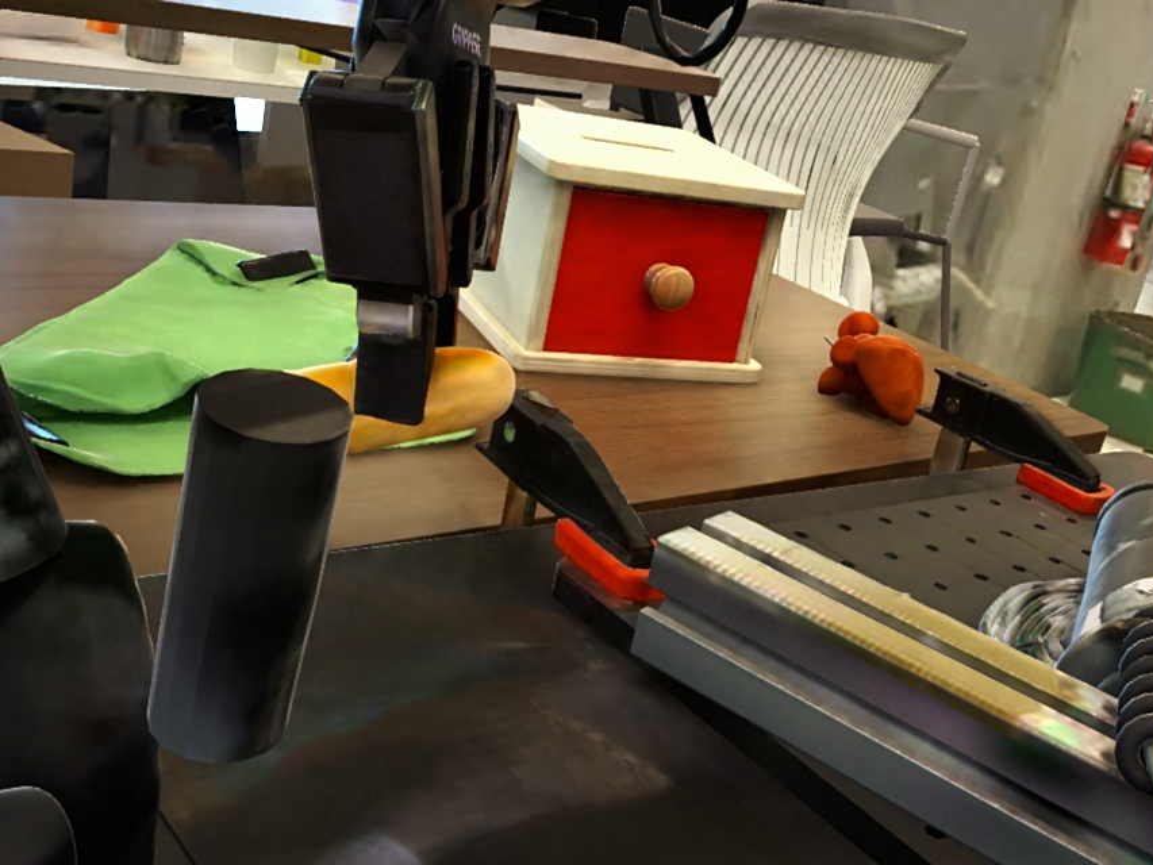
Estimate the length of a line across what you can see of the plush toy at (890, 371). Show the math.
Real size ≈ 5.6 cm
Opposite edges: (831, 348), (924, 385)
Size in pixels = √((924 − 831)² + (385 − 348)²) = 100 px
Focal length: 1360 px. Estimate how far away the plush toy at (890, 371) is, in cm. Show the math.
Distance = focal length × real size / size in pixels = 1360 × 5.6 / 100 = 76.2 cm
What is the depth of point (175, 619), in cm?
22.1
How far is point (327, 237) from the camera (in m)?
0.363
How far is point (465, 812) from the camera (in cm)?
33.7
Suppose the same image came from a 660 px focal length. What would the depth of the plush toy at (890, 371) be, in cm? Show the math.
Distance = focal length × real size / size in pixels = 660 × 5.6 / 100 = 37.0 cm
